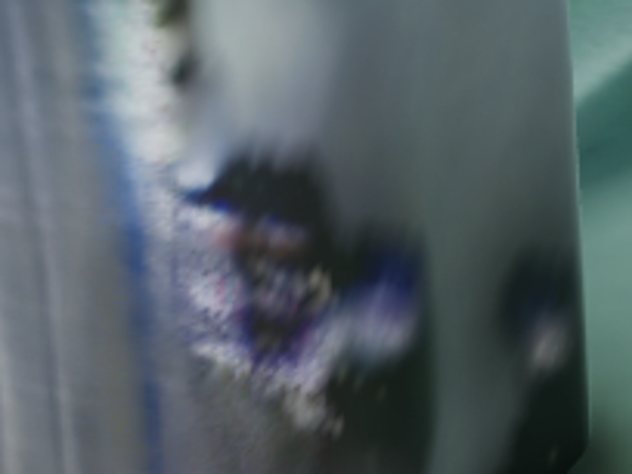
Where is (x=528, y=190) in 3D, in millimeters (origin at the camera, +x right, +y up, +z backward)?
(43, 9, -1506)

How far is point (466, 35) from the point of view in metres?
1.466

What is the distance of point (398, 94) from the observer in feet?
4.734

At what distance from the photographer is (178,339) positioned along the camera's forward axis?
4.618 ft

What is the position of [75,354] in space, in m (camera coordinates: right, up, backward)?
(-0.046, -0.023, -1.411)

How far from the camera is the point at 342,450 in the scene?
145.6 cm

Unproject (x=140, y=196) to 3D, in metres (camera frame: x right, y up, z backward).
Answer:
(-0.033, 0.008, -1.387)

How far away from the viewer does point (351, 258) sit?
4.727 feet

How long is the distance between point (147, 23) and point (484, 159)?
139 millimetres

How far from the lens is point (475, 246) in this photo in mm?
1493

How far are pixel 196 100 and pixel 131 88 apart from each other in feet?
0.046

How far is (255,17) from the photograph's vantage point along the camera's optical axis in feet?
4.551

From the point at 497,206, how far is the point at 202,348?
106 millimetres

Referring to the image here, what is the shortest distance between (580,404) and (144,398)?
168 millimetres

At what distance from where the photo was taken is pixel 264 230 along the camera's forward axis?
1.411 m

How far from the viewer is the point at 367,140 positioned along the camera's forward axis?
4.712 feet
